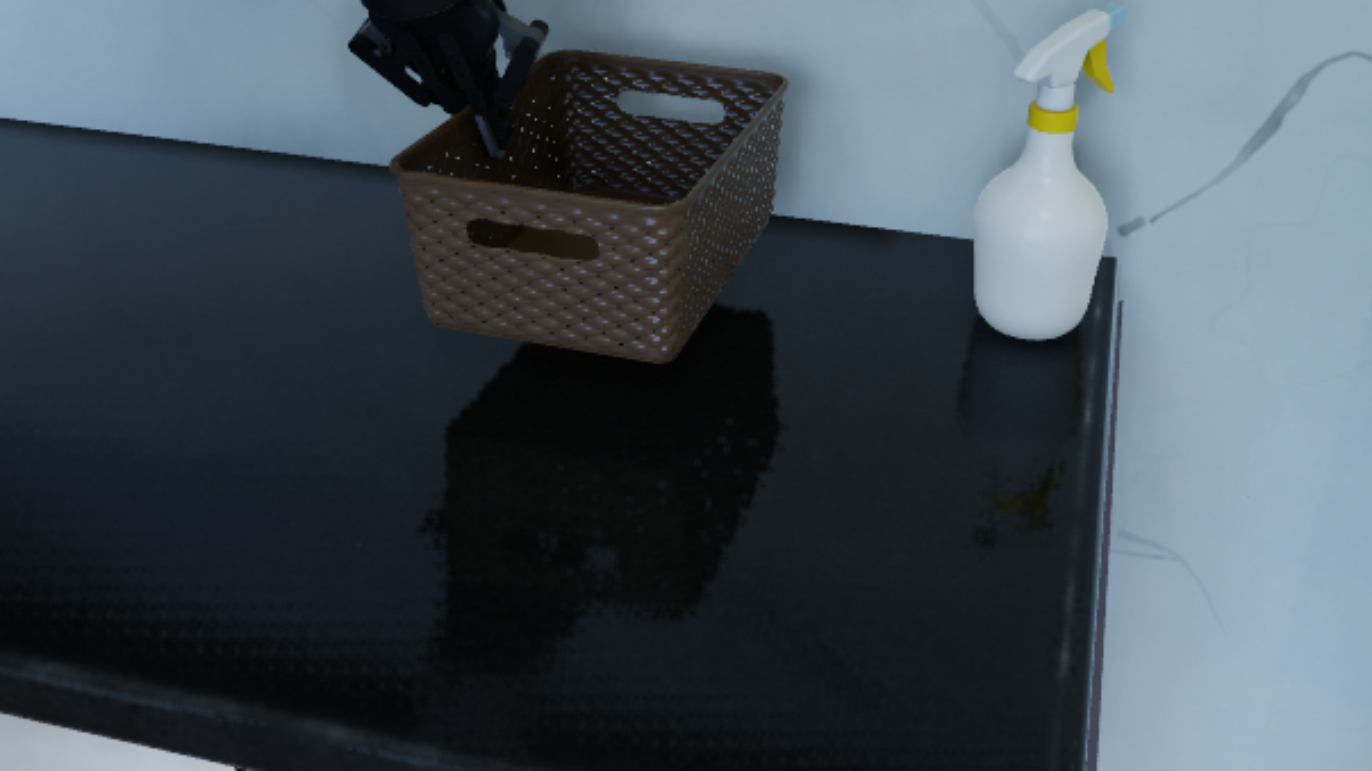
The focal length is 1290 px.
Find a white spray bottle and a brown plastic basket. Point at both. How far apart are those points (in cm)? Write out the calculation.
White spray bottle: pixel (1034, 251), depth: about 81.5 cm
Brown plastic basket: pixel (606, 269), depth: about 71.9 cm
Difference in the image plane: about 25.5 cm
Depth difference = 81.5 - 71.9 = 9.6 cm
Total distance = sqrt(difference in the image plane^2 + depth difference^2) = sqrt(25.5^2 + 9.6^2) = 27.2 cm
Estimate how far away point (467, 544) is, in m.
0.659
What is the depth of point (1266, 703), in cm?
112.8
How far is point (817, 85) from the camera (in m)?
0.967
